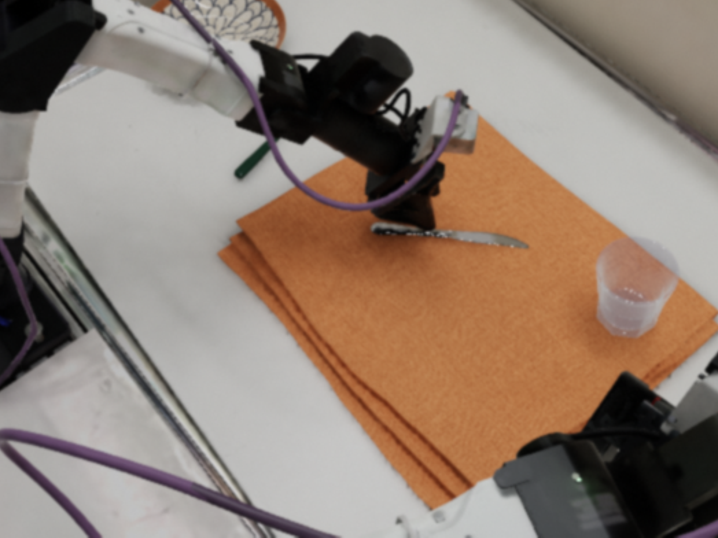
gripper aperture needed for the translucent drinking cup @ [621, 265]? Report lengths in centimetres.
7.9

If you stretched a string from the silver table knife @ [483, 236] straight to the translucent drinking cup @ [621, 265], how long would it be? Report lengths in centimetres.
16.8

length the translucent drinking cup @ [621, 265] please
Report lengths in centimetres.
11.3

